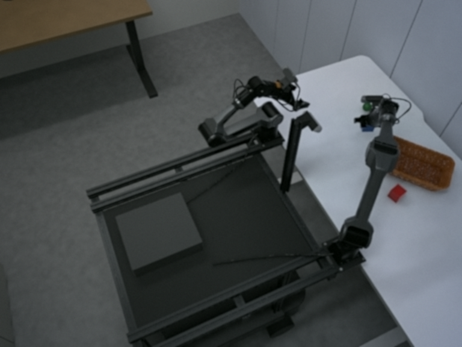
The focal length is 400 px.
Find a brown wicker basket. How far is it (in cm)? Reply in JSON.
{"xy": [400, 175], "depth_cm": 164.1}
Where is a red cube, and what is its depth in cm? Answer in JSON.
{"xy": [400, 192], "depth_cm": 159.5}
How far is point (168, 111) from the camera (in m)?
2.95
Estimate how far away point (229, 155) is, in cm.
169.2
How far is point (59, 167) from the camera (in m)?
2.67
